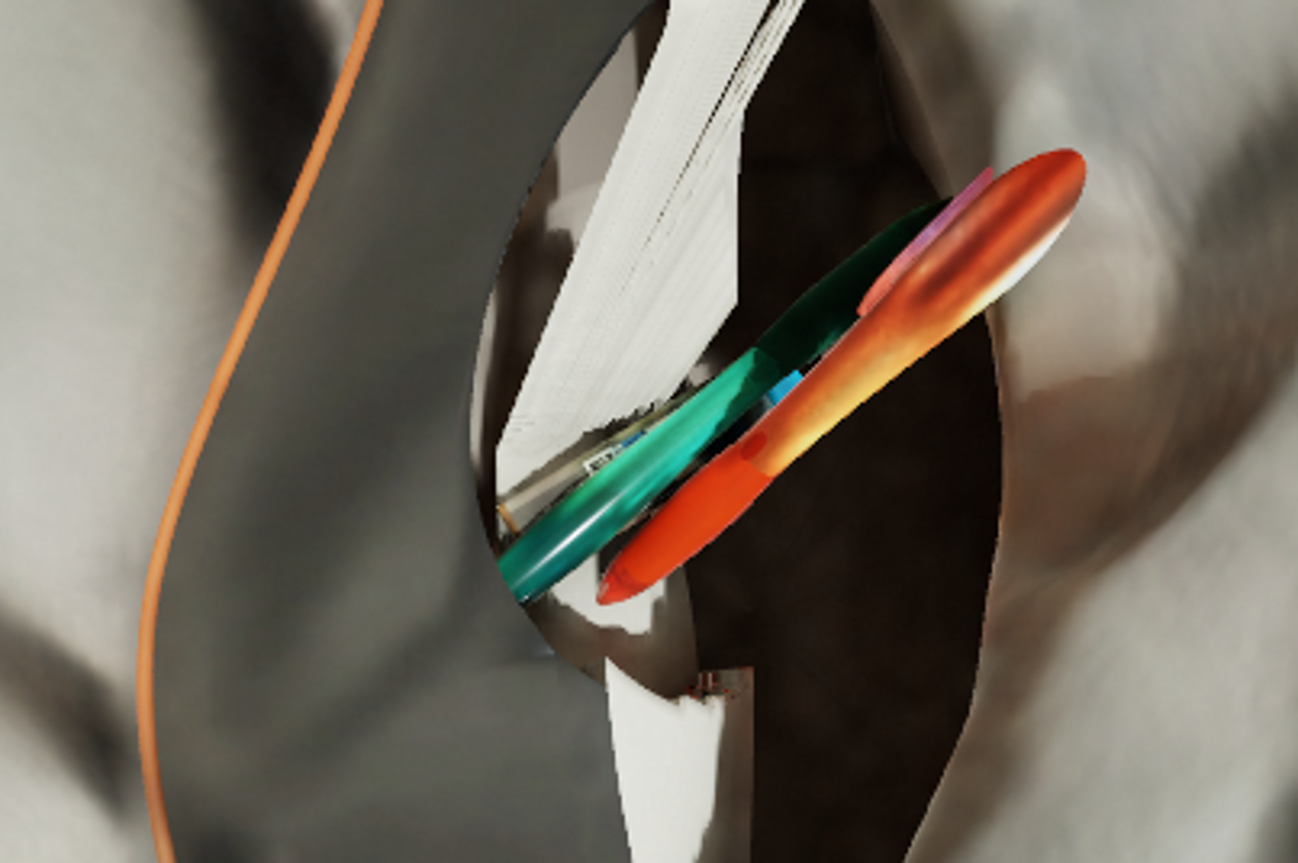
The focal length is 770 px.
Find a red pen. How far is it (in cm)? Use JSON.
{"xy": [903, 317], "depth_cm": 11.8}
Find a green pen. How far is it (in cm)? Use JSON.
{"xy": [591, 500], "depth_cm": 15.8}
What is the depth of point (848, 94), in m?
0.214
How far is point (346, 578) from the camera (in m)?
0.106
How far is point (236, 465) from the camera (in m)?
0.102
